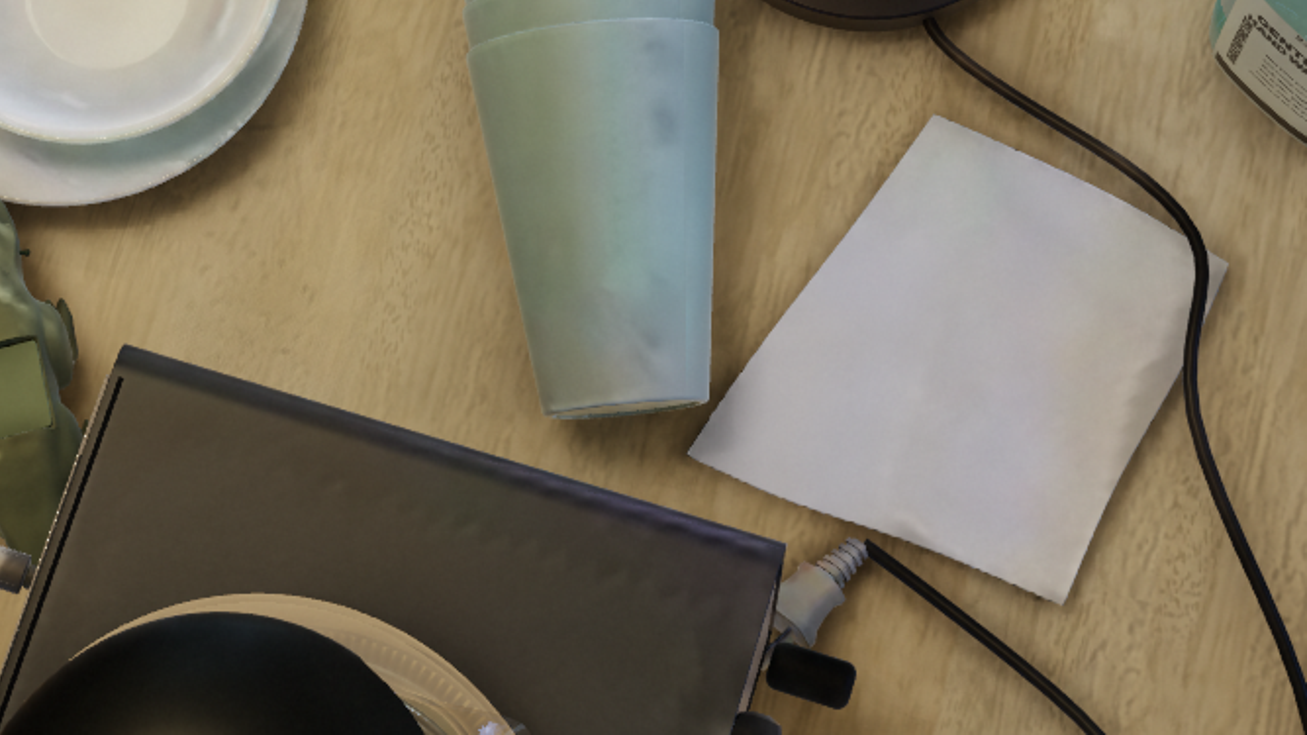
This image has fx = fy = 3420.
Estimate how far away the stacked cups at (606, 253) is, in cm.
113.4
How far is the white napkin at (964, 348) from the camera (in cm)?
121.6
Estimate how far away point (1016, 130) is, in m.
1.22
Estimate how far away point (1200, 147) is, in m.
1.21
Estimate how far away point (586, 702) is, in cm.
95.8
